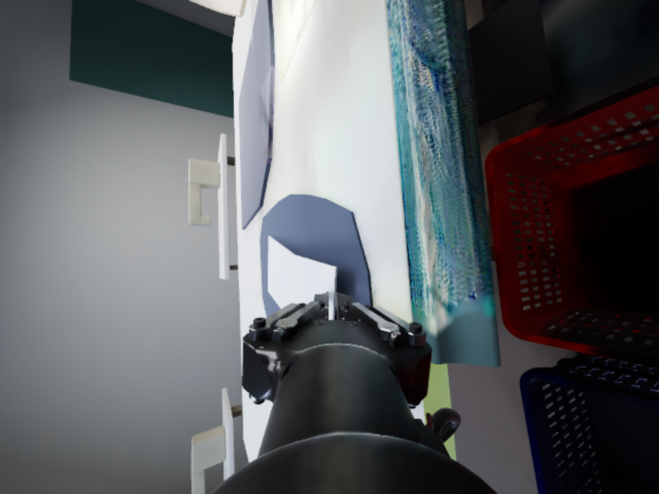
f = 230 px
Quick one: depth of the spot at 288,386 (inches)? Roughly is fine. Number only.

3

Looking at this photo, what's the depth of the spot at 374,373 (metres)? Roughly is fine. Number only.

0.07

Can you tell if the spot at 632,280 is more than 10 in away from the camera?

yes

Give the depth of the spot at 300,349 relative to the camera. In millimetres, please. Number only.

106

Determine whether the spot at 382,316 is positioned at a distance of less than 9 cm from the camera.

no

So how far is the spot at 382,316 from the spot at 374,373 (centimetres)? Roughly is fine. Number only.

6

